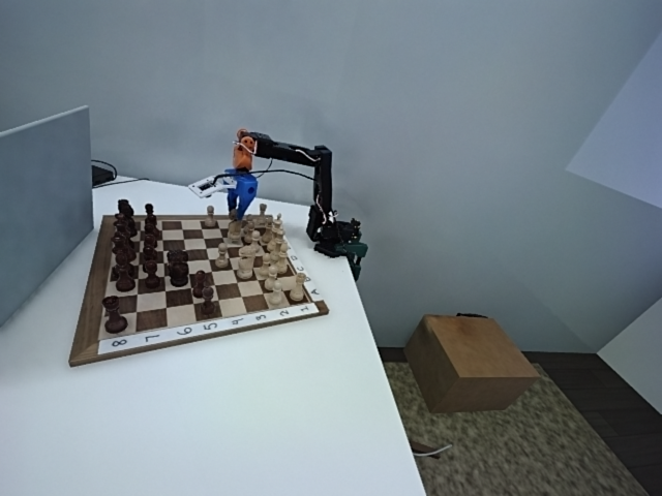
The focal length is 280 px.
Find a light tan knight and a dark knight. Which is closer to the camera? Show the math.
Light tan knight: pixel (235, 229), depth ~ 62.3 cm
Dark knight: pixel (180, 275), depth ~ 49.0 cm
Compare the depths: 49.0 < 62.3
Closer: dark knight
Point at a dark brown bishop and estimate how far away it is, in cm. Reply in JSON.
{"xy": [127, 283], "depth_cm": 46.1}
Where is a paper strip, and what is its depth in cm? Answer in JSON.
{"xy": [134, 339], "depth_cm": 39.9}
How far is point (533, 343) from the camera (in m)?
1.690
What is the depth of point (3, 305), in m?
0.372
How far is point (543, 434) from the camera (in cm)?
127.4
